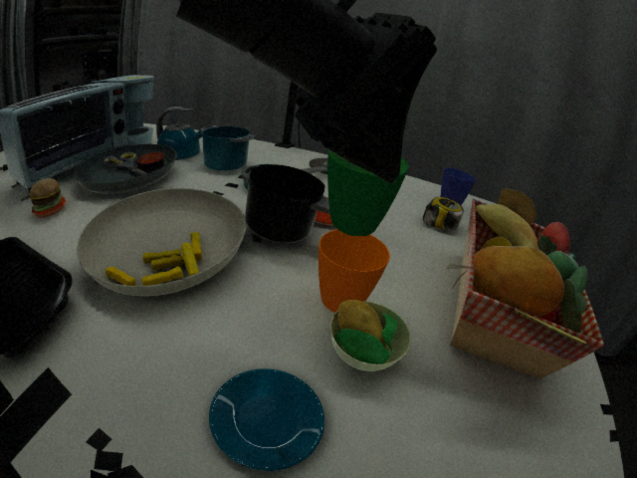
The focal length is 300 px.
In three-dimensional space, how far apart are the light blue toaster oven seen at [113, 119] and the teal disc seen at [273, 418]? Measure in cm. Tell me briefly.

Roughly 76.7 cm.

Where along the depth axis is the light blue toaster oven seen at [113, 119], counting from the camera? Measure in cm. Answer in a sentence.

It's about 61.0 cm away.

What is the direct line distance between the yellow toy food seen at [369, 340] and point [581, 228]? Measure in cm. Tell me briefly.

Around 123.5 cm, point to point.

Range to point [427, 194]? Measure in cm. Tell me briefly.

70.4 cm.

